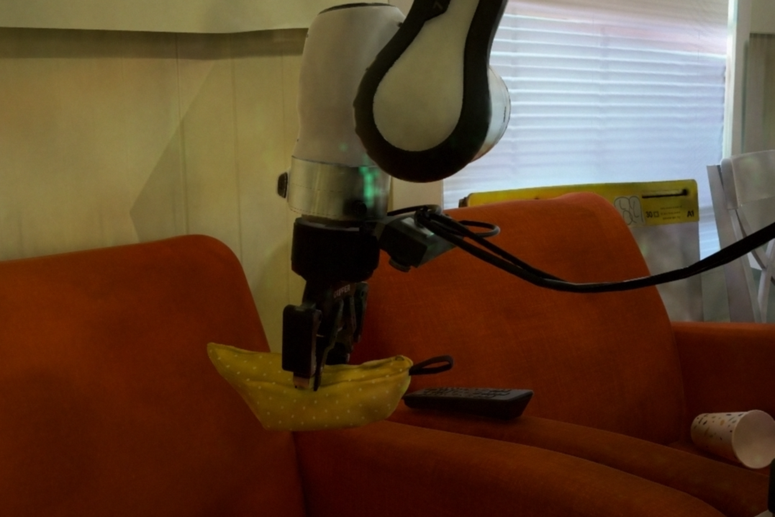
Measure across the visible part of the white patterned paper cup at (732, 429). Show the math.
Actual size: about 7.2 cm
Endpoints: (732, 412), (732, 460)
Apparent size = 460 - 412 = 48 px
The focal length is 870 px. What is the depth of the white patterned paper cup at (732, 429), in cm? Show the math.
Depth = focal length * actual size / apparent size = 870 * 7.2 / 48 = 130.5 cm
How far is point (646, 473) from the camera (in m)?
0.782
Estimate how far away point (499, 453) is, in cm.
83.4
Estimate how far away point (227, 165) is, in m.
1.188
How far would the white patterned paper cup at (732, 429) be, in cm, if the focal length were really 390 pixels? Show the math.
Depth = focal length * actual size / apparent size = 390 * 7.2 / 48 = 58.5 cm
